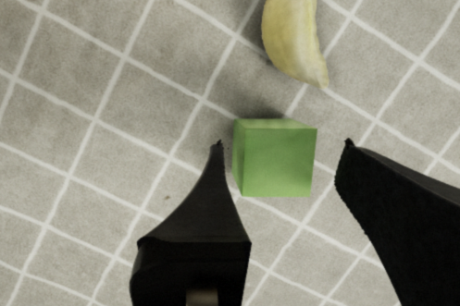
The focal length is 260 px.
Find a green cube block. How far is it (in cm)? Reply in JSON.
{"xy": [271, 159], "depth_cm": 12.0}
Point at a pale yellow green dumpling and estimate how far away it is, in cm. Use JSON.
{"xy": [289, 31], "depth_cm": 11.7}
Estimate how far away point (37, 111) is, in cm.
14.5
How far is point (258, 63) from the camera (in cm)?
14.2
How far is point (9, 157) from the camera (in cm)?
15.1
